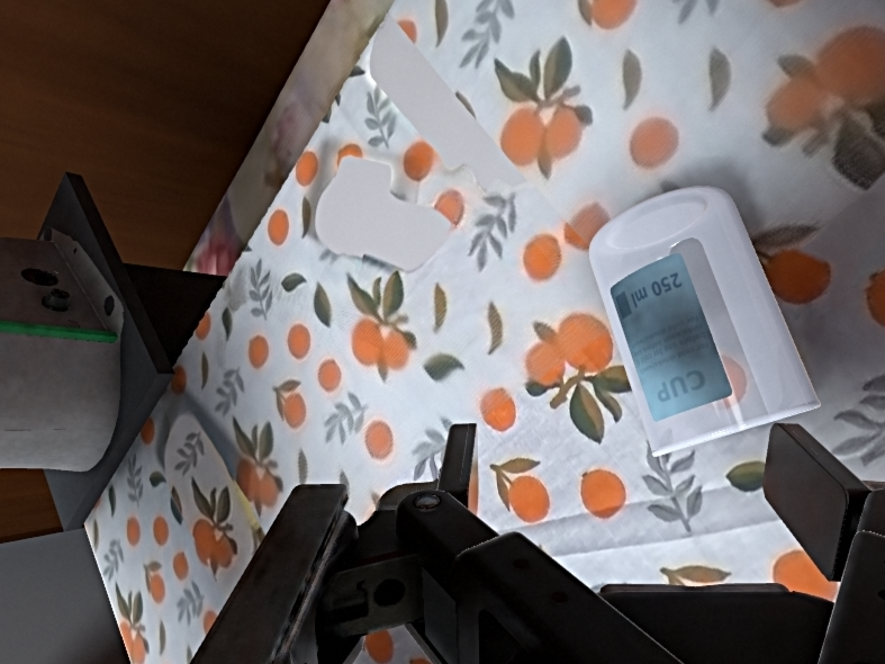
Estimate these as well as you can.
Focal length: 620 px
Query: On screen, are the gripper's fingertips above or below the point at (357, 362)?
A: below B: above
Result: A
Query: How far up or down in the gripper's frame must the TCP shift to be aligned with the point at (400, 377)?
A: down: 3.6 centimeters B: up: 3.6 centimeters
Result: A
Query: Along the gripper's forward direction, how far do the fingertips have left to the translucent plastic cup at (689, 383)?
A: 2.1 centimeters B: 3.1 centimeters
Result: A
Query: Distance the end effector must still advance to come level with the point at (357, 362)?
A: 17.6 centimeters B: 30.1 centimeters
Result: A
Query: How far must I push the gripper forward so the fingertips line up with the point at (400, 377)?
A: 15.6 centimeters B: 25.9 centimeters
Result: A
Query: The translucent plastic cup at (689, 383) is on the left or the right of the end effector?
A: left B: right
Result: B
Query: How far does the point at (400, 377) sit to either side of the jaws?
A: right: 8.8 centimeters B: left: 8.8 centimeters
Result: B
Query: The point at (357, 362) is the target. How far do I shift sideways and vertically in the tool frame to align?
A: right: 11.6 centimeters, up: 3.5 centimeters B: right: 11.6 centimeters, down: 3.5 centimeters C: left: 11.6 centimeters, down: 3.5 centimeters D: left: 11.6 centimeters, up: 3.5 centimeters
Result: C
